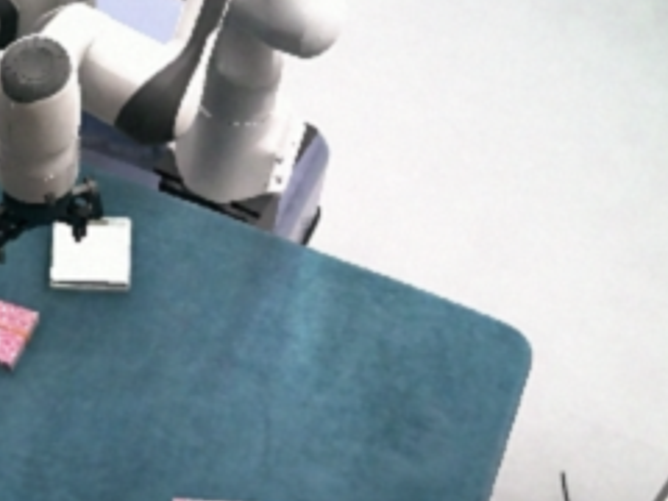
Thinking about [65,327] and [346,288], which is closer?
[65,327]

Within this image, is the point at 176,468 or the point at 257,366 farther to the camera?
the point at 257,366

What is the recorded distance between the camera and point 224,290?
1826 mm

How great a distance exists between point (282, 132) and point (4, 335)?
50.0cm

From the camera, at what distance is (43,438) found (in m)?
1.632

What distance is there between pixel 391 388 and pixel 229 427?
0.221 metres

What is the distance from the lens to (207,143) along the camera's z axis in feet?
6.126

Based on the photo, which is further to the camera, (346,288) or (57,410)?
(346,288)

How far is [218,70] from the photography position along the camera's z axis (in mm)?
1769

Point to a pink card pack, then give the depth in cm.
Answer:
(15,327), 170.7 cm

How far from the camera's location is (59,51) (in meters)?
1.283

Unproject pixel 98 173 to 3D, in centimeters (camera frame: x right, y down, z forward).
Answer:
(-33.4, -10.9, 192.5)

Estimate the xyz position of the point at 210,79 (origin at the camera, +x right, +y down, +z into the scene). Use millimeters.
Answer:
(-163, -225, 1789)

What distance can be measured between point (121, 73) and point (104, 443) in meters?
0.517

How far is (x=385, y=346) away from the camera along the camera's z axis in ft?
5.943

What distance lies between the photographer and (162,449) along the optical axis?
5.417ft

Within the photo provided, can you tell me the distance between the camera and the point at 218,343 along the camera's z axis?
1.768 metres

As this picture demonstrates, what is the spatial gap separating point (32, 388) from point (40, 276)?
0.178m
